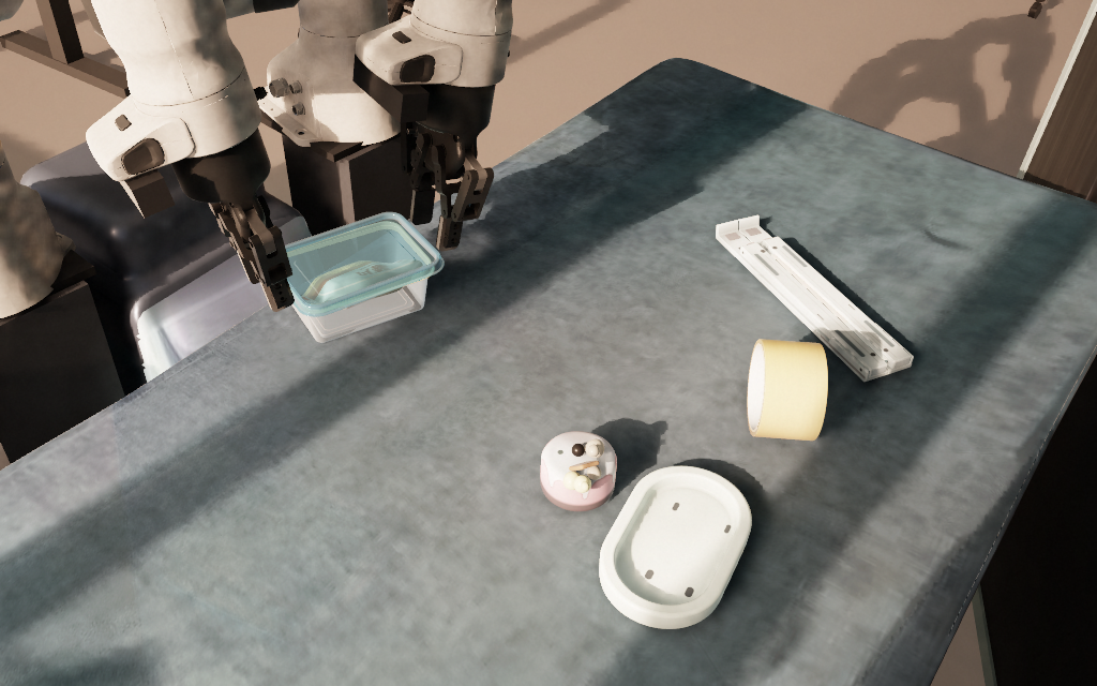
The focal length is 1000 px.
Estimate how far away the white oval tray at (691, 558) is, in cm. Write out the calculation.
True size ~ 10.2 cm
Edge pixels: (617, 518), (731, 575)
Size in pixels = sqrt((731 - 617)**2 + (575 - 518)**2) = 127 px
Distance from the camera = focal length * true size / size in pixels = 1000 * 10.2 / 127 = 80.3 cm
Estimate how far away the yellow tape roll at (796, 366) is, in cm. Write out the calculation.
True size ~ 8.7 cm
Edge pixels: (784, 438), (791, 340)
Size in pixels = sqrt((791 - 784)**2 + (438 - 340)**2) = 98 px
Distance from the camera = focal length * true size / size in pixels = 1000 * 8.7 / 98 = 88.8 cm
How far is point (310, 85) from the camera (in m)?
1.258
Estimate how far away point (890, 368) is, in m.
0.997
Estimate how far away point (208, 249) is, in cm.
120.0
